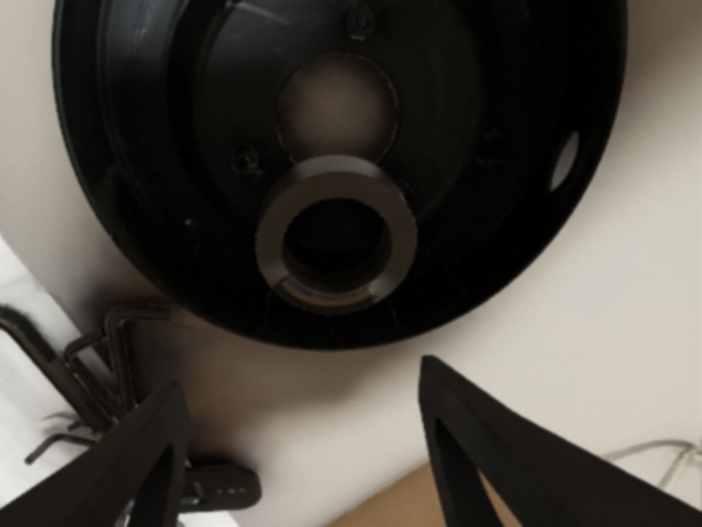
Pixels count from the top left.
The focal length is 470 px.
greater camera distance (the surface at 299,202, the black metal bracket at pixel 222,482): the black metal bracket at pixel 222,482
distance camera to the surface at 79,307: 17.9 cm
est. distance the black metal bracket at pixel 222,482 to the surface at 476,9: 23.0 cm
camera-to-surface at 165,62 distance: 14.0 cm
